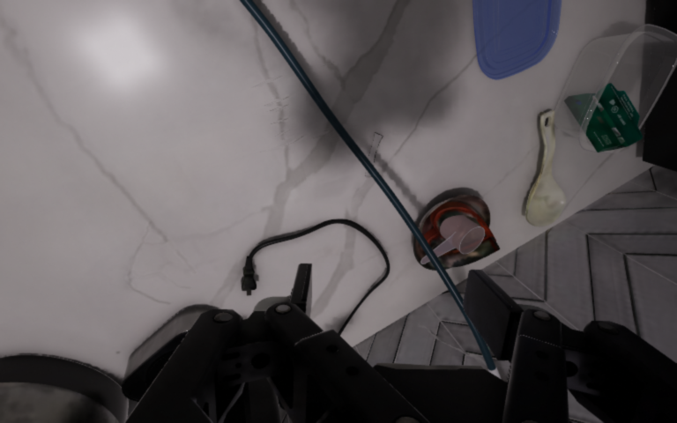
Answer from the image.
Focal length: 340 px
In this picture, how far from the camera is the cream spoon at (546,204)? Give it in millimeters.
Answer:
In camera coordinates, the cream spoon at (546,204) has a depth of 571 mm.
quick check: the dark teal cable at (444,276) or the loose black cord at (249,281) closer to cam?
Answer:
Comparing the dark teal cable at (444,276) and the loose black cord at (249,281), the smaller distance from the camera belongs to the dark teal cable.
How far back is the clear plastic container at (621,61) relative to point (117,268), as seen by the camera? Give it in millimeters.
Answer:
The clear plastic container at (621,61) is more remote from the camera than point (117,268) by 87 mm.
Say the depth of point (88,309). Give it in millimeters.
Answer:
From the lens, point (88,309) is about 408 mm away.
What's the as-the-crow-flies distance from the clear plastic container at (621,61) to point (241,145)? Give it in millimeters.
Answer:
From the clear plastic container at (621,61) to point (241,145) it is 544 mm.
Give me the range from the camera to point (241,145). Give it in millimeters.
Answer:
The image puts point (241,145) at a depth of 375 mm.
